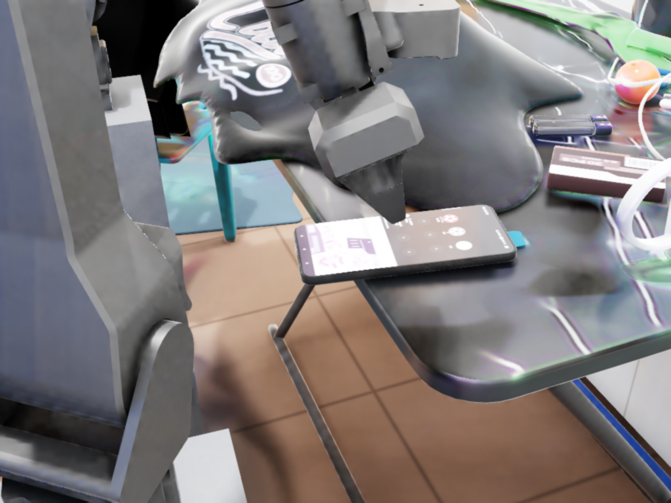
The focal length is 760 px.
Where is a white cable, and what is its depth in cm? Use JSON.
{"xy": [656, 155], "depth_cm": 68.6}
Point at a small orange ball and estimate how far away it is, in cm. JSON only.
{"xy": [647, 72], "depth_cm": 78.1}
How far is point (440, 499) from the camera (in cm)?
117.4
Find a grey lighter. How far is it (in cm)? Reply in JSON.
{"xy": [589, 130], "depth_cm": 74.5}
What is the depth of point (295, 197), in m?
1.959
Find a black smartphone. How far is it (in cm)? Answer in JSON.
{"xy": [328, 255], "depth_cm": 57.2}
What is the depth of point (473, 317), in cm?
52.1
